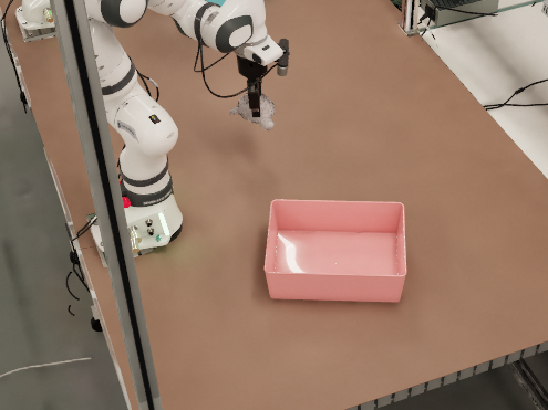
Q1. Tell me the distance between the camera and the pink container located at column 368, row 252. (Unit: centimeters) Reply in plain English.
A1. 242 centimetres.

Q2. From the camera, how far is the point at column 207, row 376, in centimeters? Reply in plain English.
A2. Somewhere near 218 centimetres.

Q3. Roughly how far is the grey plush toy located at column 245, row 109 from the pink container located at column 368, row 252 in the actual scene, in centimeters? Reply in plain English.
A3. approx 50 centimetres

